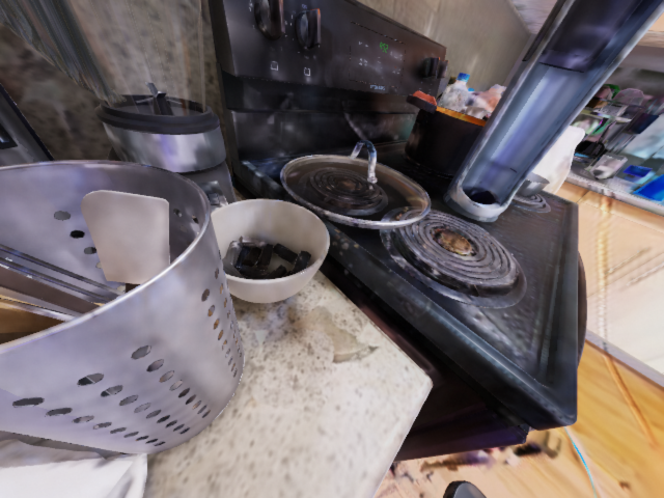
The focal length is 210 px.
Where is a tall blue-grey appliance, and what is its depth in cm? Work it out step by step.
Pixel: (533, 91)
Edges: (515, 70), (574, 118)
Size in the image = sqrt((574 - 515)^2 + (118 - 70)^2) = 76 px
Physical size: about 13.4 cm
Depth = focal length * physical size / size in the image = 210 * 13.4 / 76 = 37.0 cm
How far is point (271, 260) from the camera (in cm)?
32.2
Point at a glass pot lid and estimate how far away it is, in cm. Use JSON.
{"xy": [344, 181], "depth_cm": 36.2}
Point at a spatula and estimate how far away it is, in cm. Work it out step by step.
Pixel: (135, 238)
Edges: (95, 247), (169, 220)
Size in the image = sqrt((169 - 95)^2 + (247 - 220)^2) = 79 px
Physical size: about 3.0 cm
Depth = focal length * physical size / size in the image = 210 * 3.0 / 79 = 8.0 cm
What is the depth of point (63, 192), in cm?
12.5
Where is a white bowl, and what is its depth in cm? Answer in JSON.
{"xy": [274, 222], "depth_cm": 32.9}
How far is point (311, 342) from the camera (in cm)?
24.9
